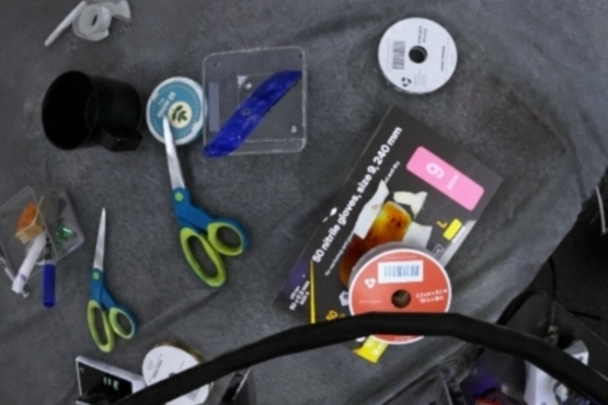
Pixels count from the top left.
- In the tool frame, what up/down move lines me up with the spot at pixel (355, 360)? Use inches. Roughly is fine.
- down 6in
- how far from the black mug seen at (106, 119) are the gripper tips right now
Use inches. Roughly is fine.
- ~14in
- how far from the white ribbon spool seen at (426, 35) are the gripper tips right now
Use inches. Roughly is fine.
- ~14in
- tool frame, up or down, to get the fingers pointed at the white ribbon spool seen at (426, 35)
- up
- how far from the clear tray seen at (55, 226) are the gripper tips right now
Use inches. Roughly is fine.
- ~17in
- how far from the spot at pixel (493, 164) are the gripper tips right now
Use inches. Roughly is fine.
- ~13in
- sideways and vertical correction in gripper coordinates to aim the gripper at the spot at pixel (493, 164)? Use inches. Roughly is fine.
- right 6in and up 4in
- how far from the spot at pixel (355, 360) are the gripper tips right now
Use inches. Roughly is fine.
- ~13in
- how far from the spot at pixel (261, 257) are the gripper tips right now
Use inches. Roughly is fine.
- ~12in
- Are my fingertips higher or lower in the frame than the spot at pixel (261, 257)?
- lower
